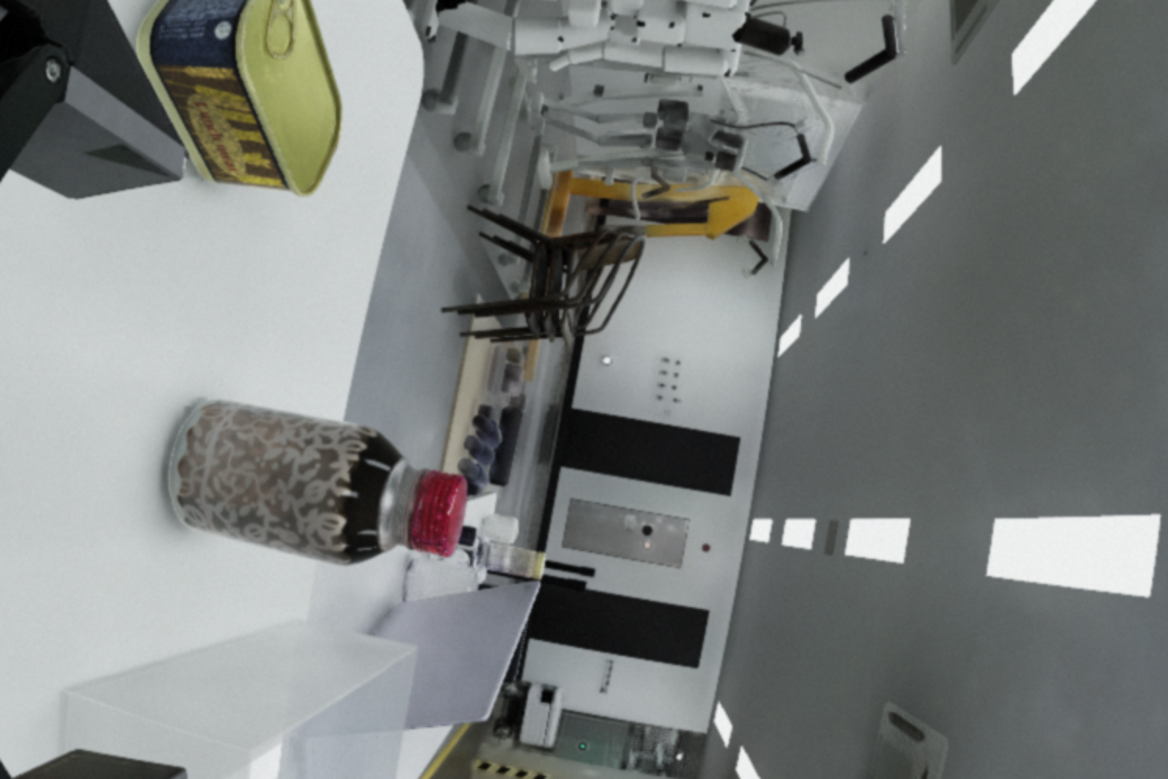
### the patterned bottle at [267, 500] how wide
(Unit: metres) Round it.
It's about 0.06 metres across.

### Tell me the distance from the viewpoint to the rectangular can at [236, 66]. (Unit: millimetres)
I'd say 254 millimetres.

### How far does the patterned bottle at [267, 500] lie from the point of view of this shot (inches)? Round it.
13 inches, roughly.

